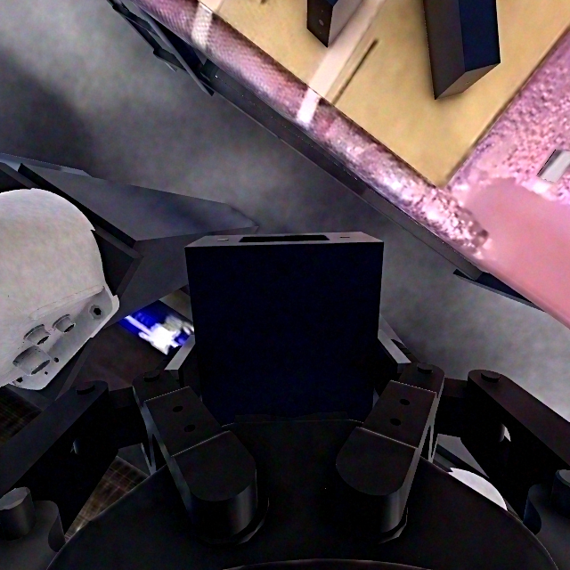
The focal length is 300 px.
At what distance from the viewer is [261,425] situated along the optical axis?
79 mm

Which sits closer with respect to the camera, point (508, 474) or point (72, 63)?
point (508, 474)

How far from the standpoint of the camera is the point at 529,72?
37.2cm

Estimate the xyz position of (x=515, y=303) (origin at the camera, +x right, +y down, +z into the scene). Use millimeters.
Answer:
(843, 67, 1114)

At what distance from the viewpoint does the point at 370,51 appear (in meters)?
0.377

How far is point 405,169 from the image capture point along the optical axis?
16.12 inches

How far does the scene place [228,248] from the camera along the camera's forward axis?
11.6cm

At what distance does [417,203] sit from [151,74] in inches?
42.67

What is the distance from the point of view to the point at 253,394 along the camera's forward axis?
134 mm

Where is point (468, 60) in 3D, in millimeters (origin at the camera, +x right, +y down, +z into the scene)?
(186, -227, 307)

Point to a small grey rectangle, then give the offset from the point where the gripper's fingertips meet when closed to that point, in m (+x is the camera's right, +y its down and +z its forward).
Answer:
(549, 173), offset (0.344, -0.177, 0.247)

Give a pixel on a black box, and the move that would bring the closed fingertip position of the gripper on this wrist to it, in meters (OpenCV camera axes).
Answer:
(476,49), offset (0.190, -0.267, 0.154)

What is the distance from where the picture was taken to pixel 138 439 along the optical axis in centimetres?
9.8

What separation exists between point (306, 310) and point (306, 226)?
101.7 cm

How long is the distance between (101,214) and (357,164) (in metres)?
0.321

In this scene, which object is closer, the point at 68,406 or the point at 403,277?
the point at 68,406

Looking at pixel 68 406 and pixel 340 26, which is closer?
pixel 68 406

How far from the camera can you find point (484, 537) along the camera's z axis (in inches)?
1.98
